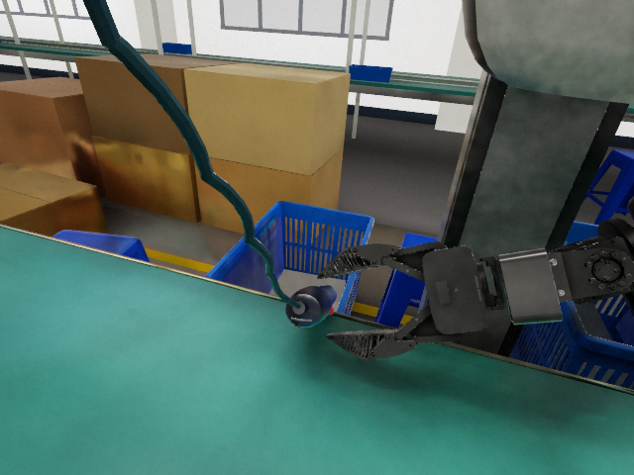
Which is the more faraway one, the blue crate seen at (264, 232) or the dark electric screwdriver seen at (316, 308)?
The blue crate

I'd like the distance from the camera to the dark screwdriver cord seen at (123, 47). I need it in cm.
Approx. 9.5 cm

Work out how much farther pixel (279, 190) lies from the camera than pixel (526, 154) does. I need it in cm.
Approx. 140.9 cm

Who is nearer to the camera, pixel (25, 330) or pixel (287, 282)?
Pixel (25, 330)

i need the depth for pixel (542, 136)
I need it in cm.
Approx. 41.4 cm

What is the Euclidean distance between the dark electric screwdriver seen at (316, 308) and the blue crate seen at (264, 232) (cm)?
Approx. 106.8 cm

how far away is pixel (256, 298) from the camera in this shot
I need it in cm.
Approx. 51.0 cm

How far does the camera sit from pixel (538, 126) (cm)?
Approx. 41.0 cm

